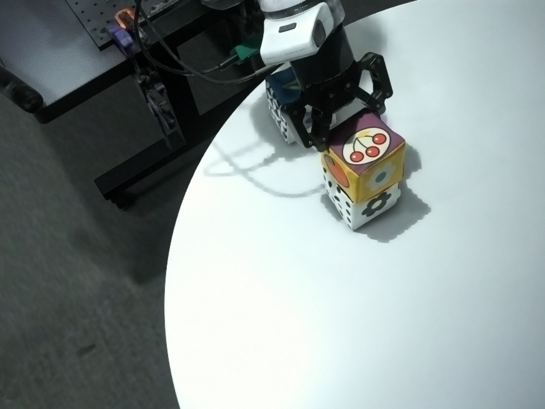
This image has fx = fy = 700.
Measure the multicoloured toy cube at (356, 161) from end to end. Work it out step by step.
Actual size ≈ 10.4 cm
Edge pixels: (334, 180), (393, 131)
Apparent size = sqrt((393 - 334)^2 + (180 - 131)^2) = 77 px
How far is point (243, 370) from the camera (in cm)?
92.7
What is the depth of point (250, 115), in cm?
111.3
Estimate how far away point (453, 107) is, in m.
1.056
